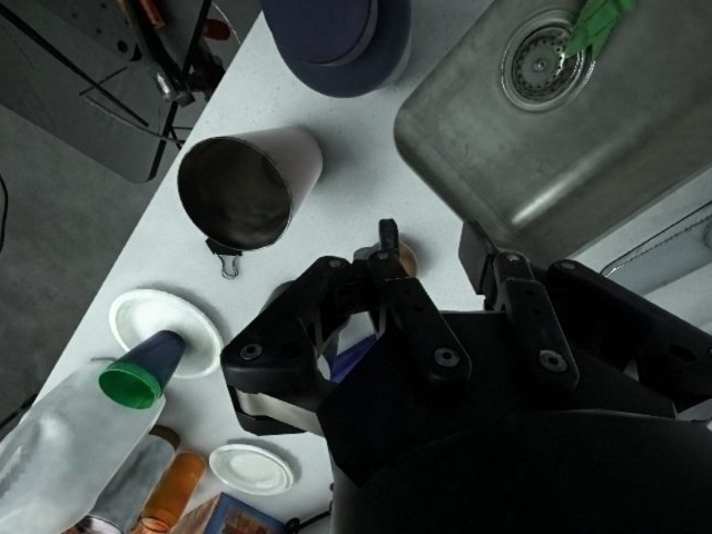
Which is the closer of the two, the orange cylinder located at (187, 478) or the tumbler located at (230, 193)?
That would be the tumbler.

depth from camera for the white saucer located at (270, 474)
Depth: 70.9 cm.

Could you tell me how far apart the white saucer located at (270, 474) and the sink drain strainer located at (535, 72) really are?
About 86.0 cm apart.

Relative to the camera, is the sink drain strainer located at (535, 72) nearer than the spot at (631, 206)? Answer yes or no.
No

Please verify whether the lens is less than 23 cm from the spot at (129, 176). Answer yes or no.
No

